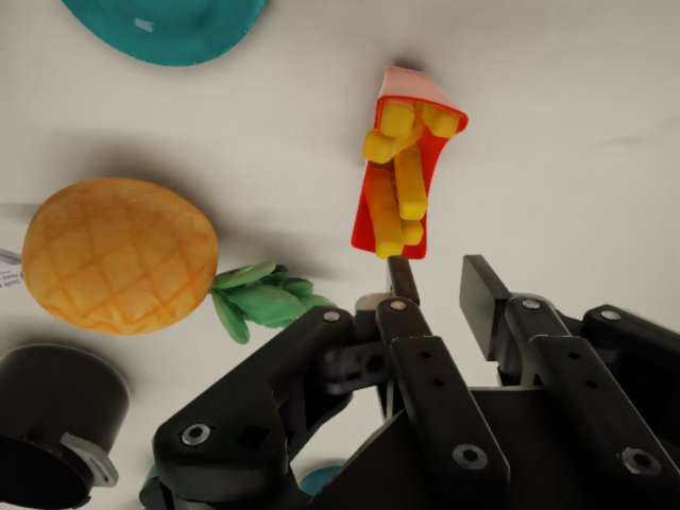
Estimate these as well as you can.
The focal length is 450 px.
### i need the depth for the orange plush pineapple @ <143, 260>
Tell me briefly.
About 223mm.

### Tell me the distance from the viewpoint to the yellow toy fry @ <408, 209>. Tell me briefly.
I'd estimate 203mm.

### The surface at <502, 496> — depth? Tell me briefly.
66mm from the camera.

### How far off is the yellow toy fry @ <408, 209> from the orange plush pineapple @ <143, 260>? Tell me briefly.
Roughly 131mm.

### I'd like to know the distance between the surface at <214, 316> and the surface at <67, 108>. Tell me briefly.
That's roughly 167mm.

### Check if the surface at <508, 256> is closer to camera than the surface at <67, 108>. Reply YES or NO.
NO

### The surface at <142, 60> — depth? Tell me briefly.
The depth is 220mm.

